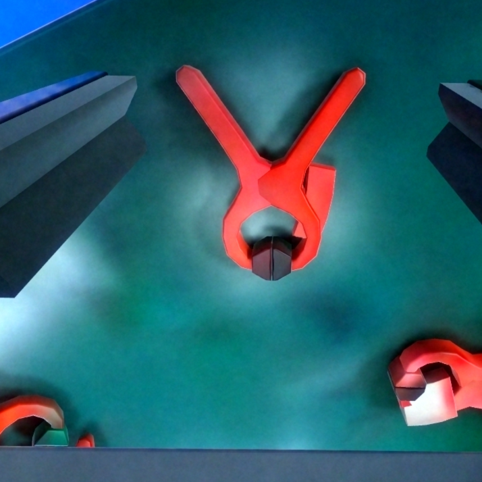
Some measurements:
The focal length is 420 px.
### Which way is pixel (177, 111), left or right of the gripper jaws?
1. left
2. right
1

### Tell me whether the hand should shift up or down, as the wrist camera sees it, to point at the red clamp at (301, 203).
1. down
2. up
1

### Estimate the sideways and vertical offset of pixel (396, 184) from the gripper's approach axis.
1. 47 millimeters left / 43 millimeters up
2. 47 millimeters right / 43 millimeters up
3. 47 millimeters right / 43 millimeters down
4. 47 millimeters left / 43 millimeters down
3

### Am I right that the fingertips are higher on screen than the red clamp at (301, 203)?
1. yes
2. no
1

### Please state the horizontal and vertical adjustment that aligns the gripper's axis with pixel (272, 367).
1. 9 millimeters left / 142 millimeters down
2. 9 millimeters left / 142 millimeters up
1

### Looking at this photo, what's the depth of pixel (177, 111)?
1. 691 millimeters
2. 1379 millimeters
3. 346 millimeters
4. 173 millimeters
4

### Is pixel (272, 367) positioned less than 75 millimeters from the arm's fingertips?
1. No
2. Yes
1

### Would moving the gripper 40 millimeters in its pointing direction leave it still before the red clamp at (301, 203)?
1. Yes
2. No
2

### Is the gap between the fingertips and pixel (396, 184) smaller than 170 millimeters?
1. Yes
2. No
1

